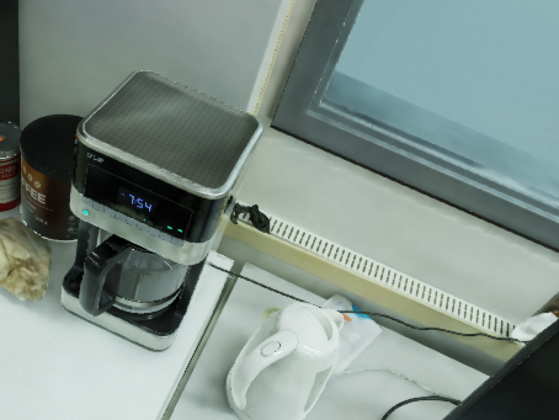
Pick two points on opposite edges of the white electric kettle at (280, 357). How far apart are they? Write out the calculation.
Real span ≈ 14.8 cm
Opposite edges: (247, 341), (327, 381)
Span in the image = √((327 - 247)² + (381 - 341)²) = 89 px
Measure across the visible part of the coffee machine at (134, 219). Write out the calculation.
Real span ≈ 40.1 cm
Opposite edges: (93, 324), (187, 86)
Span in the image = √((187 - 93)² + (324 - 86)²) = 256 px
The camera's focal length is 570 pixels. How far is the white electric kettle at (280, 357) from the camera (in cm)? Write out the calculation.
Depth = focal length × real span / span in the image = 570 × 14.8 / 89 = 94.8 cm
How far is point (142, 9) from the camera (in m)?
0.891
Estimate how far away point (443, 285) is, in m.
1.164
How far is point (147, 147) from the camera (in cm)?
69.3
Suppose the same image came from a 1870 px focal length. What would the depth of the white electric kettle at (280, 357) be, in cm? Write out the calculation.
Depth = focal length × real span / span in the image = 1870 × 14.8 / 89 = 311.0 cm
